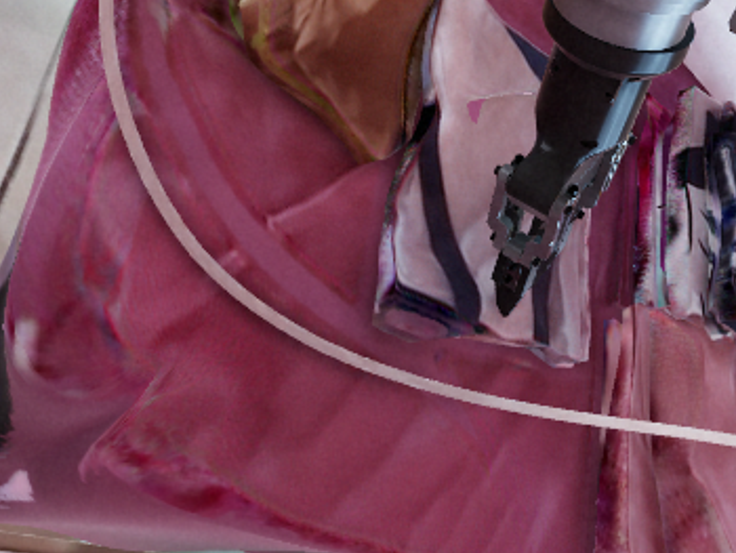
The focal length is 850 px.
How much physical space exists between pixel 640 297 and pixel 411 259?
22.5cm

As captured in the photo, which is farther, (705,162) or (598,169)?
(705,162)

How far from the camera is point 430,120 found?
486 millimetres

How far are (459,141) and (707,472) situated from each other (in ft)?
0.881

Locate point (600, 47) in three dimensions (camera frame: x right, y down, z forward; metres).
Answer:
(0.097, -0.095, 0.338)

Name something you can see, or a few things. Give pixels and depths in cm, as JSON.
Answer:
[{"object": "folded black garment", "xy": [734, 289], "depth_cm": 58.0}]

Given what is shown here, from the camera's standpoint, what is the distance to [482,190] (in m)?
0.527

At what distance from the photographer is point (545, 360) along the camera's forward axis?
0.549 meters

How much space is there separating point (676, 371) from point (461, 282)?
187 mm

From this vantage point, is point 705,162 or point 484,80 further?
point 705,162

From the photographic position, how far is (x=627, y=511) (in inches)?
21.06

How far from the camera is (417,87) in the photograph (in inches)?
19.62

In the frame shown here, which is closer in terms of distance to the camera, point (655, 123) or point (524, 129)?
point (524, 129)

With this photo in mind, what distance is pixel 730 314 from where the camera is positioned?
581 millimetres

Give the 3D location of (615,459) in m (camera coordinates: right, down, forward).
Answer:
(0.163, 0.120, 0.553)

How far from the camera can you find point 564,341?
0.541 metres

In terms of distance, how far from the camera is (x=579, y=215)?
46.4cm

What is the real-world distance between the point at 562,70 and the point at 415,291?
14.6 centimetres
